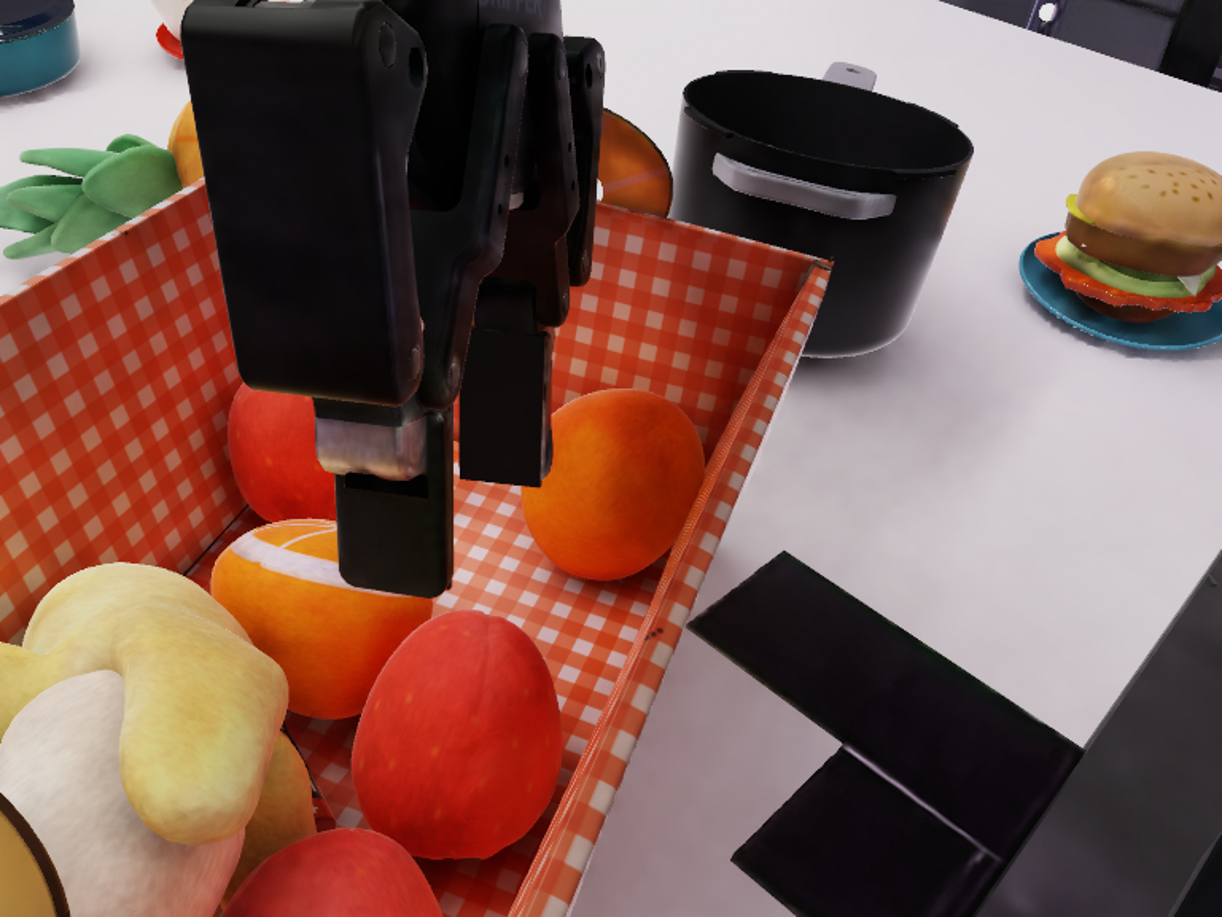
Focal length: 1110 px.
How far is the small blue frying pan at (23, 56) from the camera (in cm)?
55.5
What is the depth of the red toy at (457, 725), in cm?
24.2
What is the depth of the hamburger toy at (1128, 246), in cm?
47.9
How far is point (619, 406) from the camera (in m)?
0.32
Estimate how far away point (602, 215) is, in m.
0.33
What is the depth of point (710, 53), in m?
0.73
